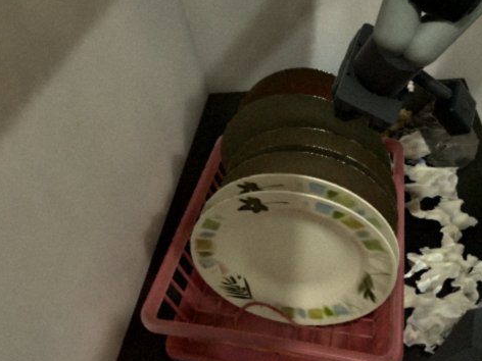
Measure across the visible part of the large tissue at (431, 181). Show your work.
True size ≈ 5.2 cm
Edges: (431, 167), (431, 197)
Apparent size = 197 − 167 = 30 px
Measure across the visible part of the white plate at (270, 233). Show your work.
True size ≈ 24.3 cm
Edges: (194, 227), (395, 285)
Apparent size = √((395 − 194)² + (285 − 227)²) = 209 px
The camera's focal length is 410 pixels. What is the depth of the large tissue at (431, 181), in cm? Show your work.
Distance from the camera = focal length × true size ÷ apparent size = 410 × 5.2 ÷ 30 = 71.1 cm
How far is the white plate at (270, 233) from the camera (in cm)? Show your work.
Distance from the camera = focal length × true size ÷ apparent size = 410 × 24.3 ÷ 209 = 47.7 cm
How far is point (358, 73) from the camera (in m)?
0.393
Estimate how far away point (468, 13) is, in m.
0.327
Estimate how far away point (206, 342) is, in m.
0.566
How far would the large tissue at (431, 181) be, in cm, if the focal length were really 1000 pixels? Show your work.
Distance from the camera = focal length × true size ÷ apparent size = 1000 × 5.2 ÷ 30 = 173.3 cm
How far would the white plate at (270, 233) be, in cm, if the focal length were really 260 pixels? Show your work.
Distance from the camera = focal length × true size ÷ apparent size = 260 × 24.3 ÷ 209 = 30.2 cm
